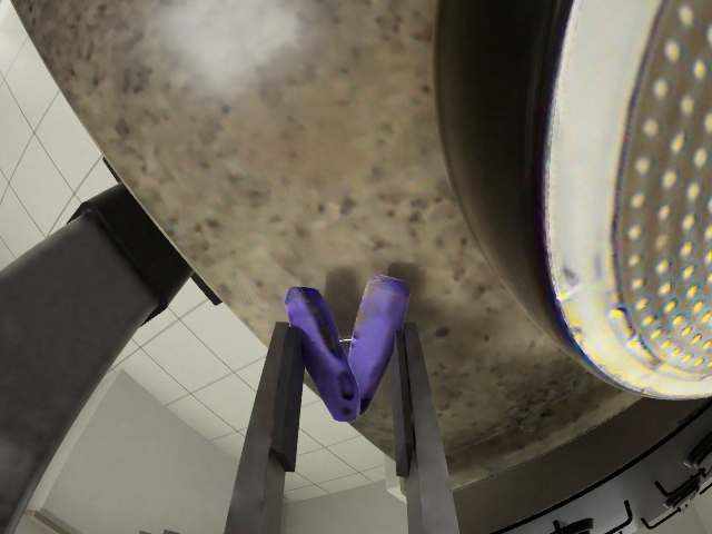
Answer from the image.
**Question:** How far would I have to move to get from pixel [512, 181] to the purple clip at [306, 305] in a straight line?
A) 0.101 m
B) 0.064 m
**Answer:** B)

**Question:** Tell me the distance from the viewpoint to the purple clip at [306, 305].
A) 0.167 m
B) 0.101 m
C) 0.276 m
**Answer:** B)

**Question:** What's the depth to pixel [179, 480]?
A) 2.229 m
B) 1.419 m
**Answer:** B)

**Question:** Guess how far pixel [512, 181] is from the lens.
A) 0.049 m
B) 0.034 m
C) 0.070 m
**Answer:** C)

**Question:** What distance separates pixel [508, 201] from the camera?
A) 0.075 m
B) 0.145 m
C) 0.281 m
**Answer:** A)

**Question:** From where this photo was taken, how far away is pixel [576, 405]?
A) 0.336 m
B) 0.163 m
**Answer:** B)

**Question:** In three-dimensional space, how far apart are pixel [179, 480] and pixel [560, 300]?
A) 3.166 m
B) 1.968 m
**Answer:** B)

**Question:** Find how much deeper pixel [87, 525] is than pixel [51, 329] in this image.
A) 0.669 m
B) 0.230 m
C) 0.393 m
D) 1.139 m
**Answer:** A)

